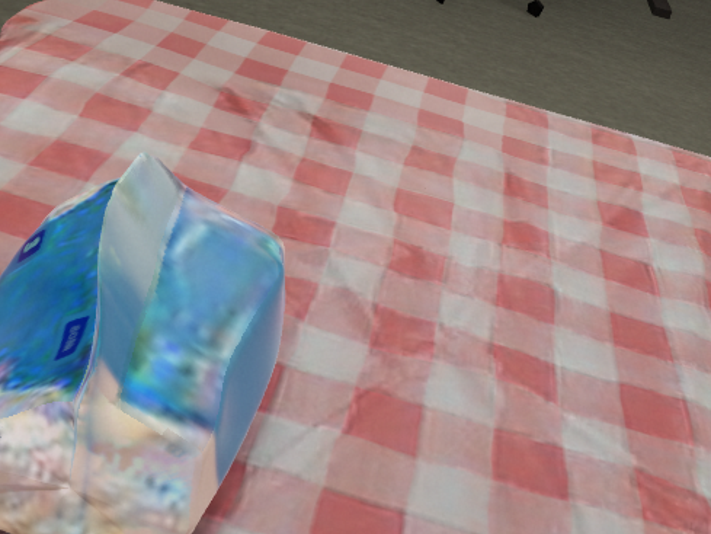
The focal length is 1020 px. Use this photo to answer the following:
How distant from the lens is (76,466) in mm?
308

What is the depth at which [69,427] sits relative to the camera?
30.4cm

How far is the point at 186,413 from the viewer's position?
0.310 m

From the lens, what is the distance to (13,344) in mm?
344

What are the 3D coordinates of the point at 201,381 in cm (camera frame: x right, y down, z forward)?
(-4.8, 3.6, 32.1)

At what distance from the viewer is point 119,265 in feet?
1.046

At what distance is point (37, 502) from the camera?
0.316 meters

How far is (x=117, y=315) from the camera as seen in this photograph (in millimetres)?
309

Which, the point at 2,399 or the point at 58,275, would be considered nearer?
the point at 2,399

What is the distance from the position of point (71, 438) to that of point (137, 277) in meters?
0.054

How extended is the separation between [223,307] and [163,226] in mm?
39

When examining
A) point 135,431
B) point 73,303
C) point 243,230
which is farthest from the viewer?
point 243,230

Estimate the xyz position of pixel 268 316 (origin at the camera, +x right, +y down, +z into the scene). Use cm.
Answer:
(-3.1, 1.7, 36.6)

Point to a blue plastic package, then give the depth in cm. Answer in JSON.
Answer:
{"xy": [109, 293], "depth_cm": 30.7}

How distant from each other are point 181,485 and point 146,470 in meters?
0.011

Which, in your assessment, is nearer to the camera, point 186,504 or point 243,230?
point 186,504

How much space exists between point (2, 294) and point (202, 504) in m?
0.118

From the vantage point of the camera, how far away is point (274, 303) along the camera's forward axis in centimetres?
37.1
